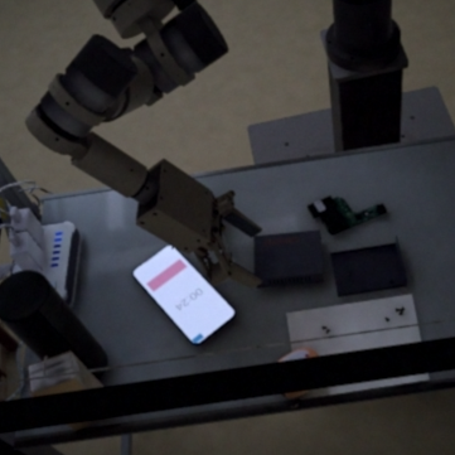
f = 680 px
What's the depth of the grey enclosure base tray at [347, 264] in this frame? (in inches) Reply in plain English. The depth is 37.5 in.
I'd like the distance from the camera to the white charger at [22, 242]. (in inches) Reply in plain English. Estimated at 36.8 in.
